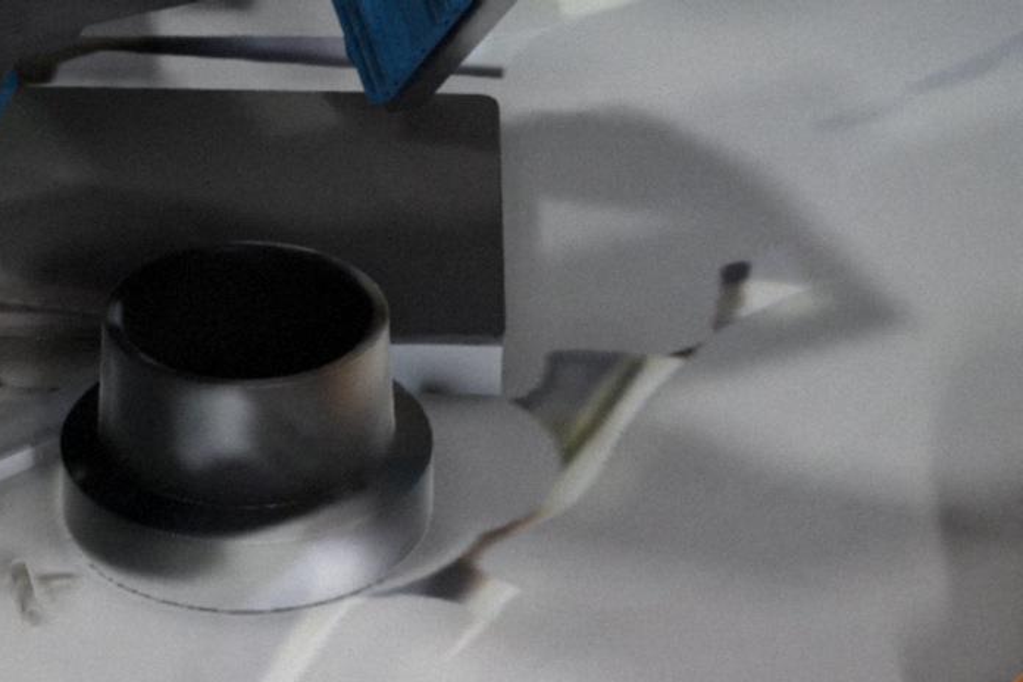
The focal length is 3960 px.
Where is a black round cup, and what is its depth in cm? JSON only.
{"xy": [290, 475], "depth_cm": 49.0}
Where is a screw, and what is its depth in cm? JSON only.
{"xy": [19, 571], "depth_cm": 49.6}
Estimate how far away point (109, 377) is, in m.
0.495
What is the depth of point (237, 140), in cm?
57.7
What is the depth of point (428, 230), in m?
0.556
